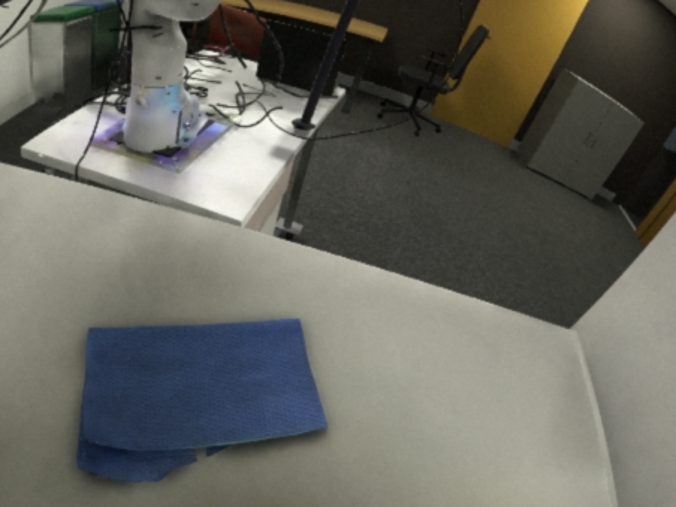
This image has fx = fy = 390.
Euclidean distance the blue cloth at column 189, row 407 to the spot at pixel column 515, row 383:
32.2 centimeters.
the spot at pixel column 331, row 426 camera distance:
28.9 centimeters.
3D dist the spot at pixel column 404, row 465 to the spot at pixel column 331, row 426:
6.8 centimeters.
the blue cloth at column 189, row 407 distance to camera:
26.6 centimeters.
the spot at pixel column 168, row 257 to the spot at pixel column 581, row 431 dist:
48.4 centimeters.
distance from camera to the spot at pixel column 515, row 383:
36.8 centimeters.
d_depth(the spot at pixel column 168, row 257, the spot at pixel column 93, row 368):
11.2 centimeters.
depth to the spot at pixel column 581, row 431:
33.7 centimeters.
